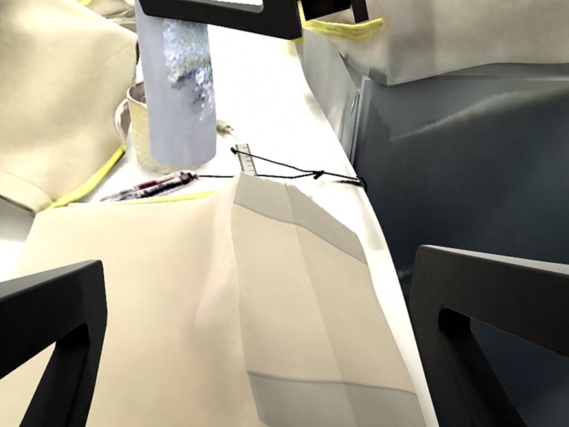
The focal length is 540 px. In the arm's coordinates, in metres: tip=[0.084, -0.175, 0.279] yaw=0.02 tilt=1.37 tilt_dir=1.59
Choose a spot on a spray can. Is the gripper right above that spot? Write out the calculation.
Spray can: pixel (180, 123)
Where the gripper would land: below the picture
Error right in the picture ≈ -0.032 m
Error up in the picture ≈ 0.194 m
Picture right, in the arm's axes = (cos(yaw), sin(yaw)) = (cos(0.02), sin(0.02)) = (1.000, 0.020)
Picture up, in the arm's axes = (-sin(yaw), cos(yaw)) = (-0.020, 1.000)
Move = error right × picture right + error up × picture up = -0.032 × (1.000, 0.020) + 0.194 × (-0.020, 1.000) = (-0.036, 0.193) m
New position = tip + move = (0.084, -0.175) + (-0.036, 0.193) = (0.048, 0.018) m
Length of the move = √((-0.036)² + 0.193²) = 0.196 m
Lined up (within 0.02 m)? 0.196 ≥ 0.02, so no
